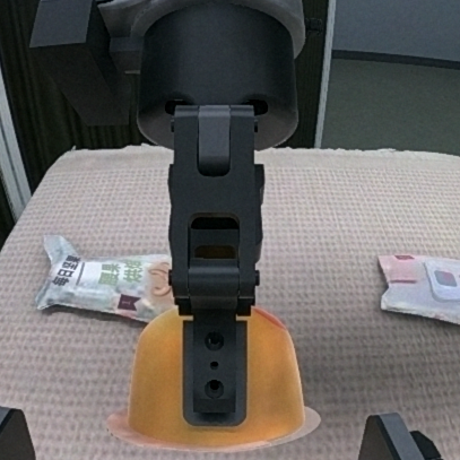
How much more must the gripper move forward for its fingers to be level with pixel [93, 235], in inches?
Answer: 16.3 inches
what sideways move puts the gripper in line with pixel [93, 235], in inches?
Answer: left: 5.7 inches
